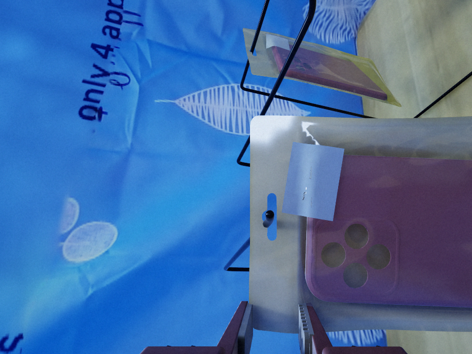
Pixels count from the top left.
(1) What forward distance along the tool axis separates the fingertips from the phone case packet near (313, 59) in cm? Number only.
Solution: 20.8
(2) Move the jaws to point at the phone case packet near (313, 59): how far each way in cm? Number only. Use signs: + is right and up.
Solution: (+4.7, +24.9)
